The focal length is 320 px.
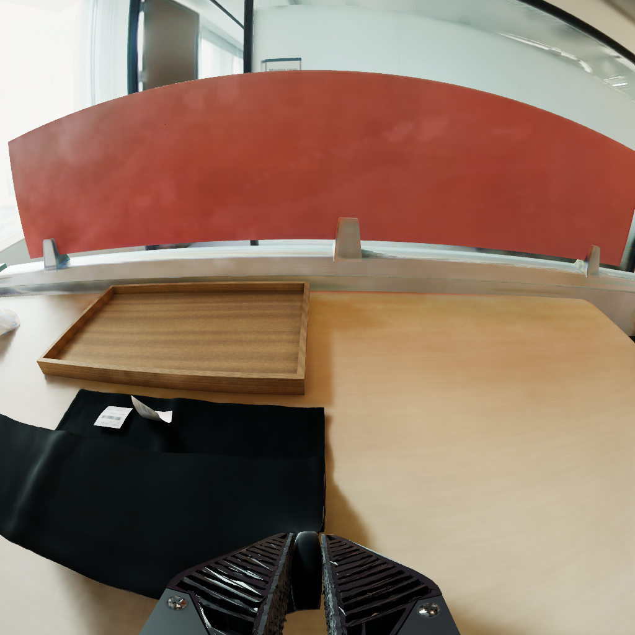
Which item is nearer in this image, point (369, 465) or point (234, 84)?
point (369, 465)

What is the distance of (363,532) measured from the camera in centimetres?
21.2

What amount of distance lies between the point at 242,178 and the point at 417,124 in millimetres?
315

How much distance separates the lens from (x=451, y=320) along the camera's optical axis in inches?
18.95

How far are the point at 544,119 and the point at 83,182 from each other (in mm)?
915

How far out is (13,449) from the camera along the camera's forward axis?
0.128 meters

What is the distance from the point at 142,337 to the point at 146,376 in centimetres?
10.7

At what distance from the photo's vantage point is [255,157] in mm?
489

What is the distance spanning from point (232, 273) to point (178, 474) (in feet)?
1.517

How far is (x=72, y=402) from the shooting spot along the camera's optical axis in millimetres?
302

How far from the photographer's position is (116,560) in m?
0.094

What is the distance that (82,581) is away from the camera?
0.469 feet

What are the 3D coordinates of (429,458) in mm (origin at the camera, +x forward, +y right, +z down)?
(272, 106, 134)

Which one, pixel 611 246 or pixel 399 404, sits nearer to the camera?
pixel 399 404

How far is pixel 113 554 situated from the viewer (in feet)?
0.315

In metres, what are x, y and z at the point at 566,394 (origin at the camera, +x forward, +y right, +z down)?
(0.327, 0.329, 0.101)

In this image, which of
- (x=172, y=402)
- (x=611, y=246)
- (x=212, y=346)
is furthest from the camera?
(x=611, y=246)
